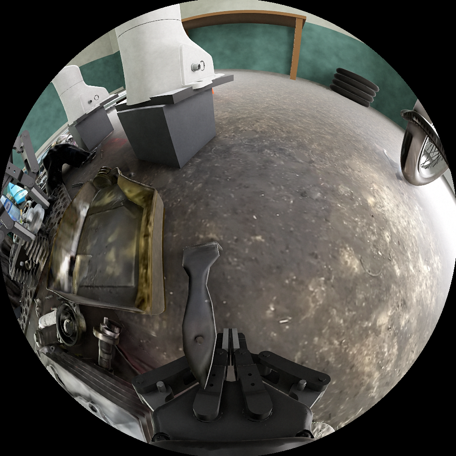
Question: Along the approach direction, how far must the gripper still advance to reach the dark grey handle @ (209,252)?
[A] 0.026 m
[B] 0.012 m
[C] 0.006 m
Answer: A

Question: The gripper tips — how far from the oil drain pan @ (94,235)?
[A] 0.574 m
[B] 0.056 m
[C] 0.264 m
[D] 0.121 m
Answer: C

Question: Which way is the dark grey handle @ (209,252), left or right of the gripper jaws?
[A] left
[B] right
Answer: A

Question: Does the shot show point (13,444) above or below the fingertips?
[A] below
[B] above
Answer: A

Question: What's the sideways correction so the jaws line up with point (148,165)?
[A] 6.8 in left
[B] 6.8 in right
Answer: A

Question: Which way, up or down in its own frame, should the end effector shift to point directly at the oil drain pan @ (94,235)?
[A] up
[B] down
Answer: A

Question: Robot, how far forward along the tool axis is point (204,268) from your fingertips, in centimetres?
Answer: 0.6 cm

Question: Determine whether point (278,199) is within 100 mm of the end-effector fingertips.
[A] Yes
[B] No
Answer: B

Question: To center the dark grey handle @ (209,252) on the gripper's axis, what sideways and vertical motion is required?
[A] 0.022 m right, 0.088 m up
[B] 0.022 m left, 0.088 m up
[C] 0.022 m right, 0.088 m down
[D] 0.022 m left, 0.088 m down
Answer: B

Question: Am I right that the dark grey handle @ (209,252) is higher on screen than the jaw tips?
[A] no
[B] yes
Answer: B

